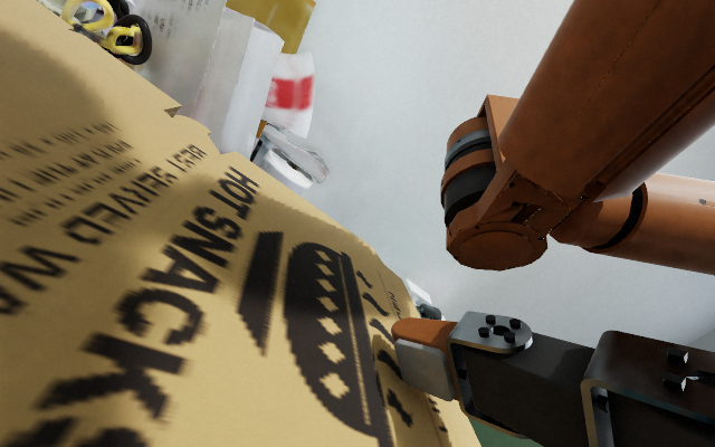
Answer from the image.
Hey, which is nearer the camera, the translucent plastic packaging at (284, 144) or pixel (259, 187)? Pixel (259, 187)
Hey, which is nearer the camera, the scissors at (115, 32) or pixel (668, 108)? Pixel (668, 108)
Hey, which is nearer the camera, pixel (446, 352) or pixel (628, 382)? Pixel (628, 382)
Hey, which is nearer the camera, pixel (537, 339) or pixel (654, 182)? Pixel (537, 339)
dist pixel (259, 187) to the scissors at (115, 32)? Approximately 27.9 cm
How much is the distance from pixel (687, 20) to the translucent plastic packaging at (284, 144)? Approximately 49.1 cm
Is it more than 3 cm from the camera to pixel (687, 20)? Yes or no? Yes
